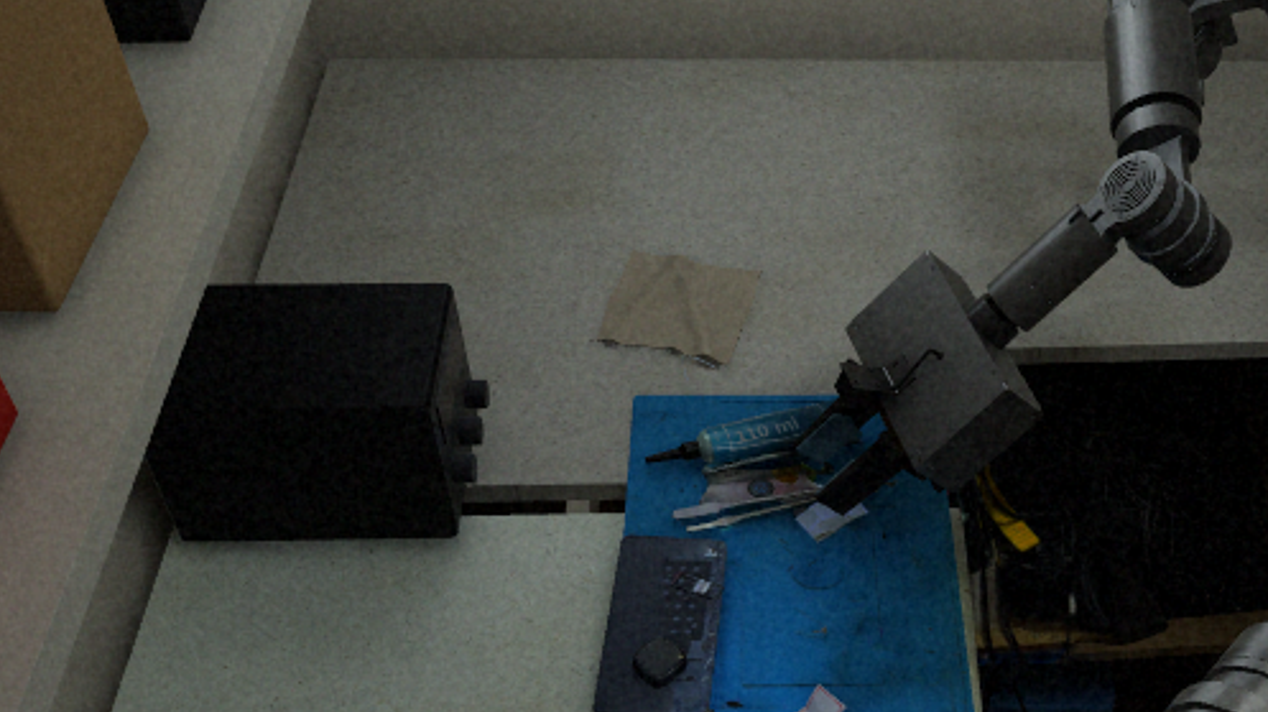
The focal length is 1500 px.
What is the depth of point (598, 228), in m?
1.360
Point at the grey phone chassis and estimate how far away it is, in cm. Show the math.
Location: (649, 562)
Edges: (607, 621), (716, 635)
Apparent span = sqrt((716 - 607)^2 + (635 - 621)^2) = 110 px
Actual span: about 7.7 cm
Distance from the camera = focal length * actual span / apparent span = 1500 * 7.7 / 110 = 105.0 cm
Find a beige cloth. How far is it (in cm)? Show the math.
Location: (705, 315)
Edges: (612, 293), (747, 318)
Apparent span = sqrt((747 - 612)^2 + (318 - 293)^2) = 137 px
Actual span: about 12.0 cm
Distance from the camera = focal length * actual span / apparent span = 1500 * 12.0 / 137 = 131.4 cm
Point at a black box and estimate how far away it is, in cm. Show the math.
Location: (378, 430)
Edges: (316, 283), (316, 541)
Apparent span = 541 - 283 = 258 px
Actual span: about 18.6 cm
Distance from the camera = focal length * actual span / apparent span = 1500 * 18.6 / 258 = 108.1 cm
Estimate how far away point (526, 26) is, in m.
1.540
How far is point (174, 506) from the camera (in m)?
1.062
